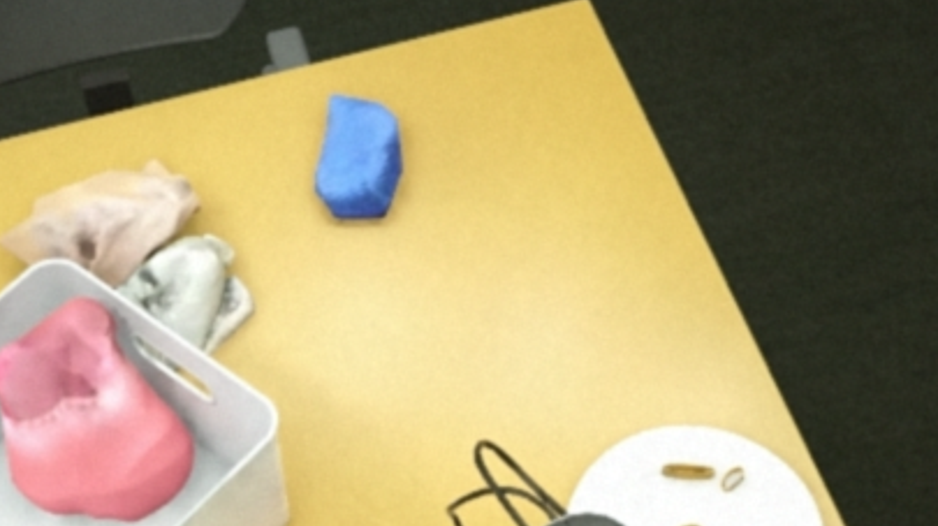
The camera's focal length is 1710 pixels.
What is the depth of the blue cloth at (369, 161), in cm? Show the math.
True size ≈ 8.6 cm
Edges: (322, 153), (402, 168)
Size in the image = √((402 − 322)² + (168 − 153)²) = 81 px
Depth = focal length × true size ÷ size in the image = 1710 × 8.6 ÷ 81 = 181.6 cm
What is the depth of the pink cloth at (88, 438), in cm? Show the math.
True size ≈ 19.5 cm
Edges: (21, 336), (141, 519)
Size in the image = √((141 − 21)² + (519 − 336)²) = 219 px
Depth = focal length × true size ÷ size in the image = 1710 × 19.5 ÷ 219 = 152.3 cm
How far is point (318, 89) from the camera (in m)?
1.82
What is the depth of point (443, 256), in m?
1.70
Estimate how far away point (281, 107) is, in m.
1.81
